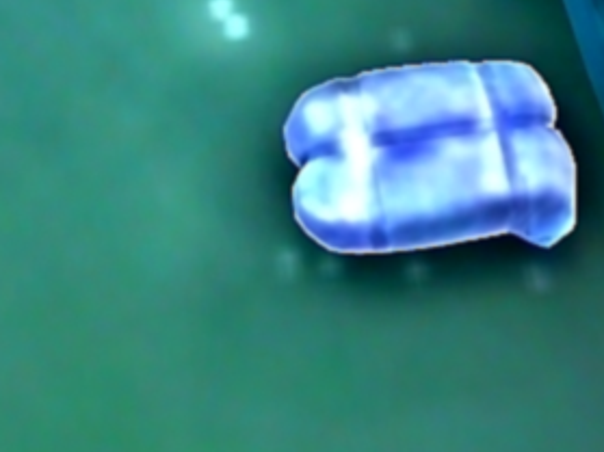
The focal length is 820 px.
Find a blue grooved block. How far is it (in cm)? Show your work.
Position in the image: (470, 143)
Edges: (292, 161), (569, 151)
Span in pixels = sqrt((569 - 292)^2 + (161 - 151)^2) = 277 px
Physical span: about 4.9 cm
Distance = focal length * physical span / span in pixels = 820 * 4.9 / 277 = 14.5 cm
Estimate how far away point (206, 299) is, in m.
0.144
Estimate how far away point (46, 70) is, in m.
0.171
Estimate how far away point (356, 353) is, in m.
0.139
